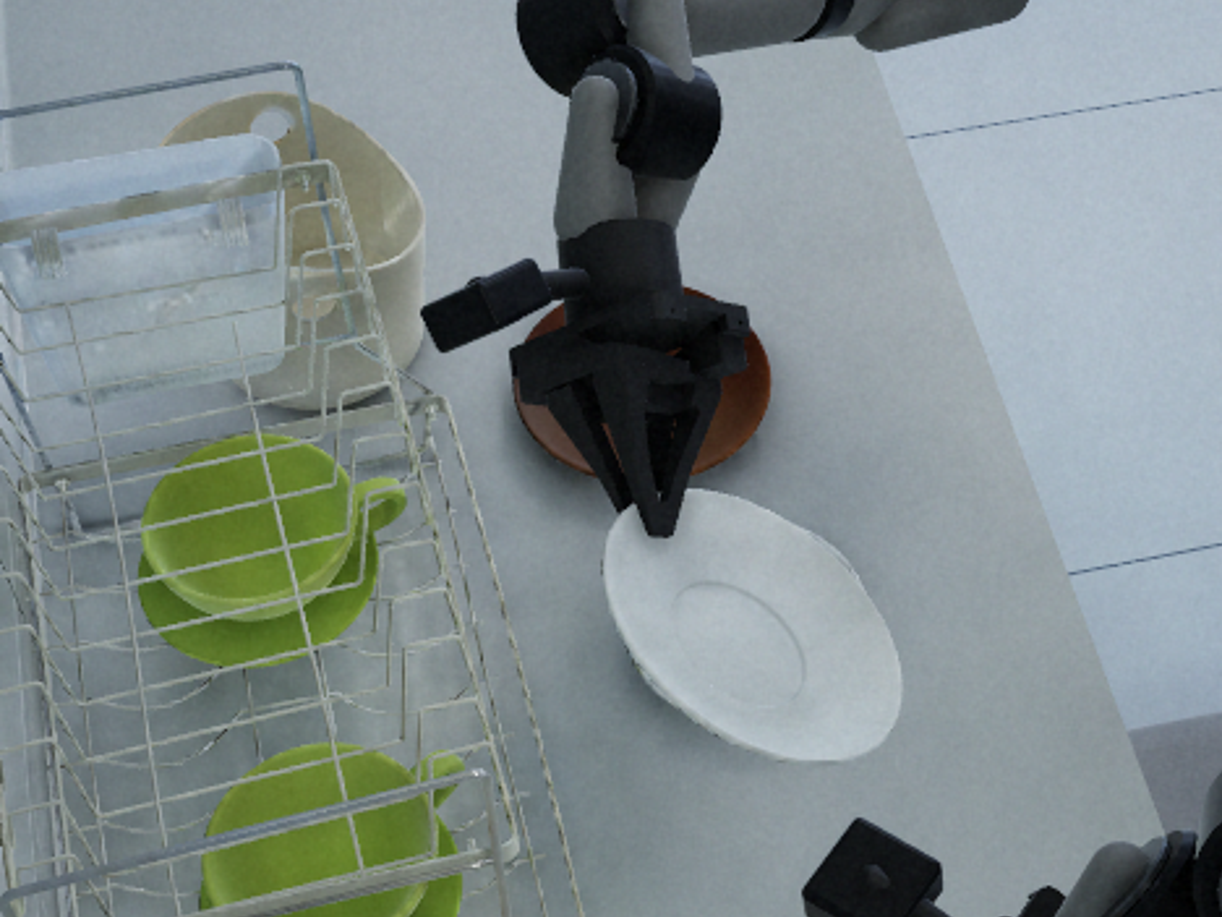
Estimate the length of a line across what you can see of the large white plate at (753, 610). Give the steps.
True span ≈ 15.7 cm
Opposite edges: (629, 505), (873, 749)
Span in the image = √((873 − 629)² + (749 − 505)²) = 345 px
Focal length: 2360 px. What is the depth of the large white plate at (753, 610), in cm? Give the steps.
Depth = focal length × true span / span in the image = 2360 × 15.7 / 345 = 107.4 cm
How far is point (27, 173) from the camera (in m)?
1.19
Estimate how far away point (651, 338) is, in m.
1.11
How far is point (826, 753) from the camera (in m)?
1.04
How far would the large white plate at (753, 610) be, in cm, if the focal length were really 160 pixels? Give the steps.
Depth = focal length × true span / span in the image = 160 × 15.7 / 345 = 7.3 cm
